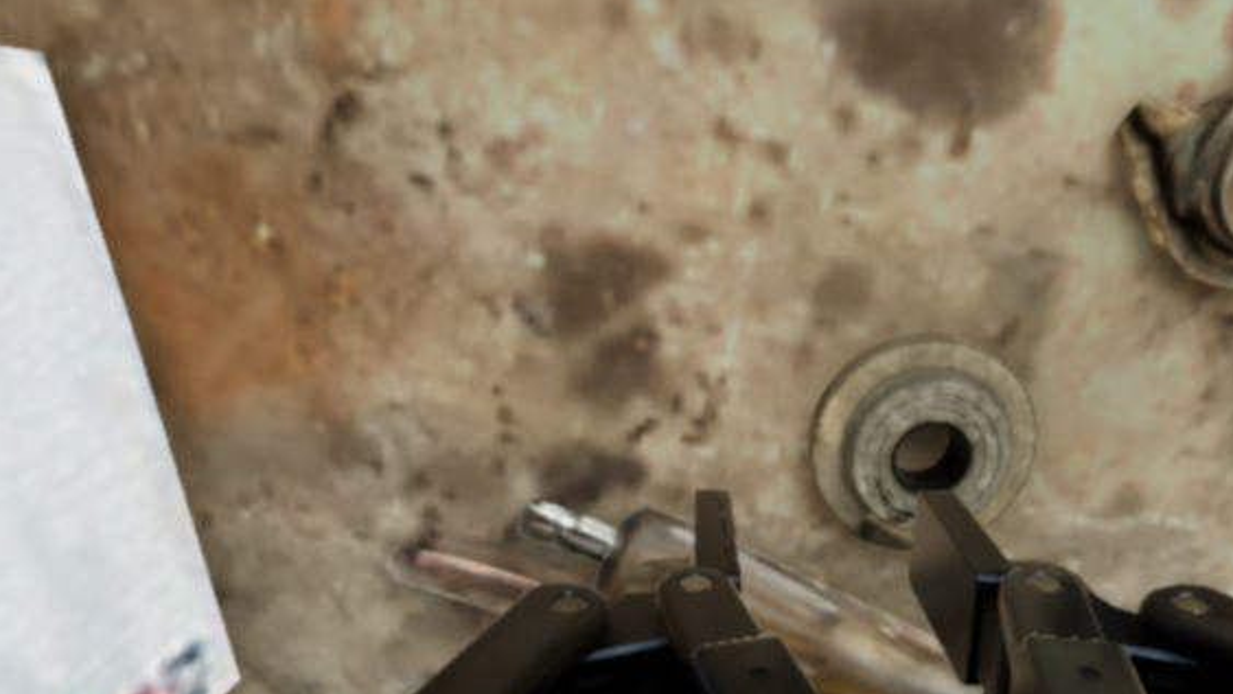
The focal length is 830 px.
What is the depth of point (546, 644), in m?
0.11
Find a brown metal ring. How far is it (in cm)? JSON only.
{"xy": [1205, 143], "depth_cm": 18.9}
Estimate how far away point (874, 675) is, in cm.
21.5
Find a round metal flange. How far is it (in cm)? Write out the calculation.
Pixel: (927, 366)
Opposite edges: (810, 470), (1033, 404)
Size in the image = √((1033 − 810)² + (470 − 404)²) = 233 px
Real size ≈ 5.8 cm
Depth = focal length × real size / size in the image = 830 × 5.8 / 233 = 20.7 cm
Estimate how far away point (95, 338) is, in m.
0.20
